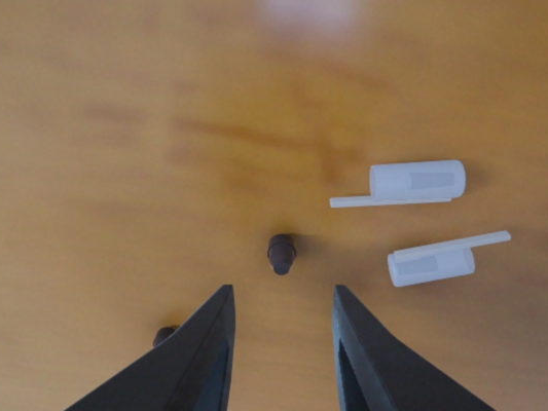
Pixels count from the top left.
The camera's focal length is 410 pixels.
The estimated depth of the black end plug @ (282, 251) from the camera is five inches.
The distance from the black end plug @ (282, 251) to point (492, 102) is three inches.
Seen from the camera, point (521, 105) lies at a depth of four inches.
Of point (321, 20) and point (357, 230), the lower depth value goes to point (321, 20).
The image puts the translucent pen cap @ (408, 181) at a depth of four inches.
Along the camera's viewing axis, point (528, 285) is five inches out.
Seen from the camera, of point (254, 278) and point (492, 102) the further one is point (254, 278).
